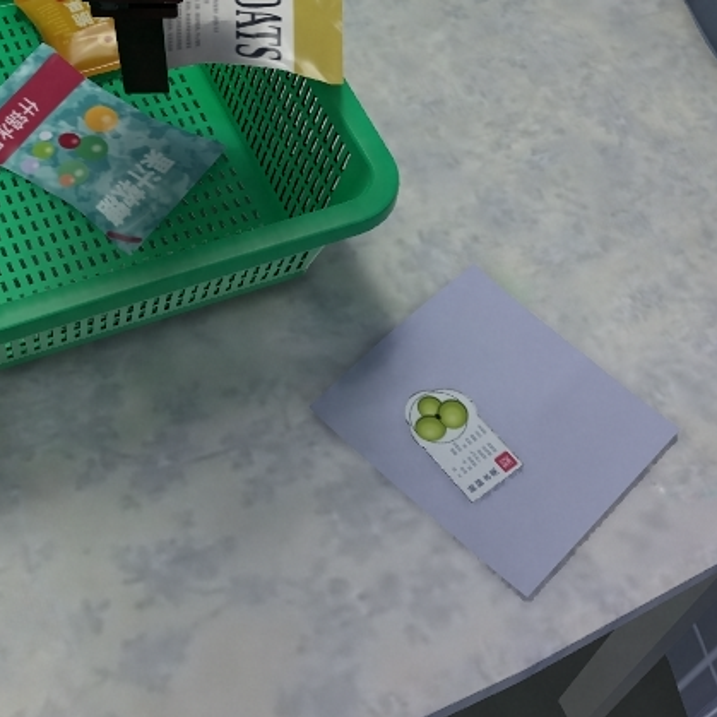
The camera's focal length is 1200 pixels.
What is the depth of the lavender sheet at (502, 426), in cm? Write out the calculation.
Physical size ≈ 15.9 cm
Edge pixels: (392, 330), (602, 513)
Apparent size = sqrt((602 - 392)^2 + (513 - 330)^2) = 279 px
Distance from the camera = focal length * physical size / apparent size = 1200 * 15.9 / 279 = 68.4 cm
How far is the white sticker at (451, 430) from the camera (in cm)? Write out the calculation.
Physical size ≈ 7.0 cm
Edge pixels: (419, 391), (496, 484)
Apparent size = sqrt((496 - 419)^2 + (484 - 391)^2) = 121 px
Distance from the camera = focal length * physical size / apparent size = 1200 * 7.0 / 121 = 69.4 cm
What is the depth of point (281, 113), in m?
0.697
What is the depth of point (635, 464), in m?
0.677
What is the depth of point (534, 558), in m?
0.640
